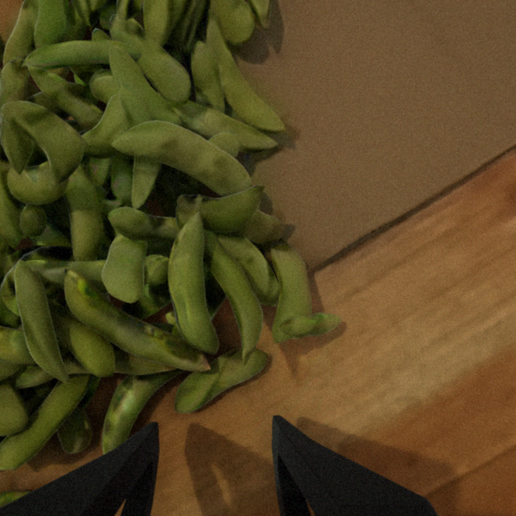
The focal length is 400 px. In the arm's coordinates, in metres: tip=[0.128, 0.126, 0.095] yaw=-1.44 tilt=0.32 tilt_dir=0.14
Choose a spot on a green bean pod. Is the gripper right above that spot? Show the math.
Green bean pod: pixel (204, 390)
Going straight down, the gripper lands at: (216, 417)
Offset right in the image ≈ -0.005 m
Offset up in the image ≈ 0.014 m
Image right, in the arm's axes = (cos(yaw), sin(yaw)) = (cos(-1.44), sin(-1.44)) = (0.130, -0.991)
Image up, in the arm's axes = (-sin(yaw), cos(yaw)) = (0.991, 0.130)
Move = offset right * image right + offset up * image up = -0.005 * (0.130, -0.991) + 0.014 * (0.991, 0.130) = (0.013, 0.007) m
Target = tip + move = (0.128, 0.126) + (0.013, 0.007) = (0.141, 0.133) m
Length of the move = sqrt(0.013^2 + 0.007^2) = 0.015 m
Lined up (within 0.02 m)? 0.015 < 0.02, so yes
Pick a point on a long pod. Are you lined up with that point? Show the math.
Long pod: pixel (136, 336)
Going straight down, the gripper lands at: (216, 417)
Offset right in the image ≈ -0.029 m
Offset up in the image ≈ 0.037 m
Image right, in the arm's axes = (cos(yaw), sin(yaw)) = (cos(-1.44), sin(-1.44)) = (0.130, -0.991)
Image up, in the arm's axes = (-sin(yaw), cos(yaw)) = (0.991, 0.130)
Move = offset right * image right + offset up * image up = -0.029 * (0.130, -0.991) + 0.037 * (0.991, 0.130) = (0.033, 0.034) m
Target = tip + move = (0.128, 0.126) + (0.033, 0.034) = (0.161, 0.160) m
Length of the move = sqrt(0.033^2 + 0.034^2) = 0.047 m
Lined up (within 0.02 m)? 0.047 >= 0.02, so no
